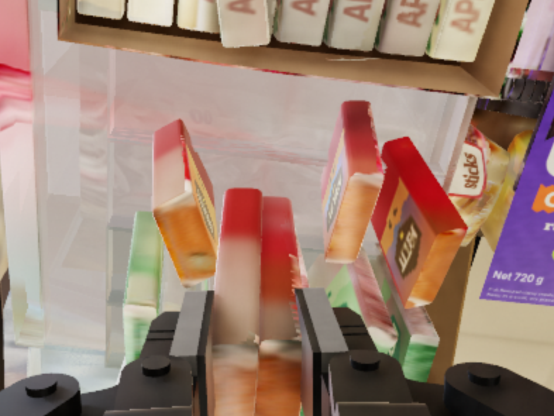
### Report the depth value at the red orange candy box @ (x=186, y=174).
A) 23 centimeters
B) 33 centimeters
A

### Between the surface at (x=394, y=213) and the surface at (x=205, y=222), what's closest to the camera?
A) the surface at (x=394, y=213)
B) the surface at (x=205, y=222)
B

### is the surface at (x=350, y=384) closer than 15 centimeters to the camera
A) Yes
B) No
A

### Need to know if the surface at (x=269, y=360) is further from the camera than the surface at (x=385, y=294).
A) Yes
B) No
B

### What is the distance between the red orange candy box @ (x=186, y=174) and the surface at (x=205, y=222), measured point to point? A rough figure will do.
2 centimeters

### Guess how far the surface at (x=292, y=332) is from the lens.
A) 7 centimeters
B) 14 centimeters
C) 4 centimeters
B

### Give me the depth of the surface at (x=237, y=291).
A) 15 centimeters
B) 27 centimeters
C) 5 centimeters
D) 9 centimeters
A

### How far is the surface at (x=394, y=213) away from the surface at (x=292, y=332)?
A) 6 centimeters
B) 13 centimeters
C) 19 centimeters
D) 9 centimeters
B

